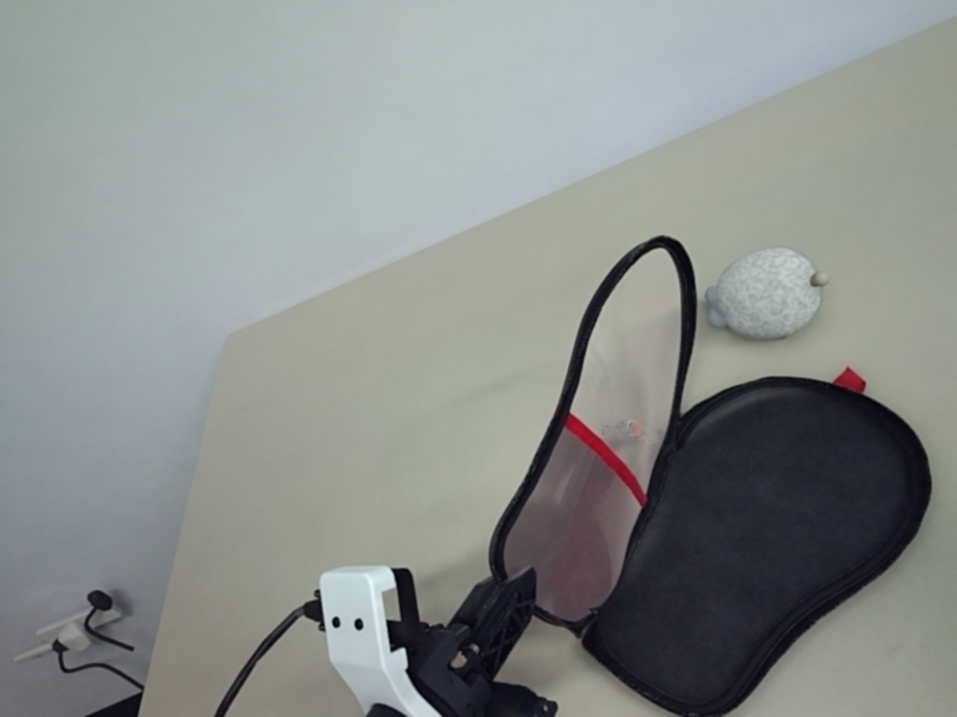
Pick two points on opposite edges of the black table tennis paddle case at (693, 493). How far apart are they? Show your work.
Physical span ≈ 21.7 cm
Edges: (560, 395), (842, 603)
Span in pixels = √((842 - 560)² + (603 - 395)²) = 350 px
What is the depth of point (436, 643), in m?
0.33
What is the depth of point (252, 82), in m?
0.80
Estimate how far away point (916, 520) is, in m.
0.42
